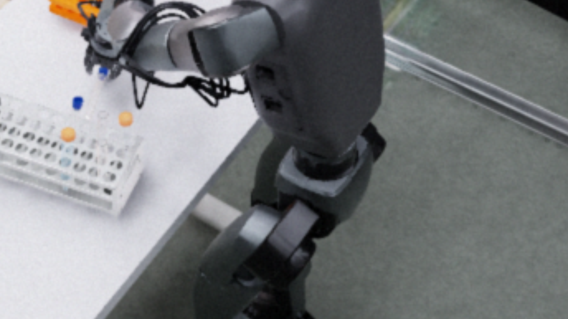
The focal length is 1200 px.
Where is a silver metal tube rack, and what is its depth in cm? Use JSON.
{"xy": [38, 154], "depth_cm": 181.5}
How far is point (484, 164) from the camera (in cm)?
269.4
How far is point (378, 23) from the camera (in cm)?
161.2
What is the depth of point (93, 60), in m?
1.840
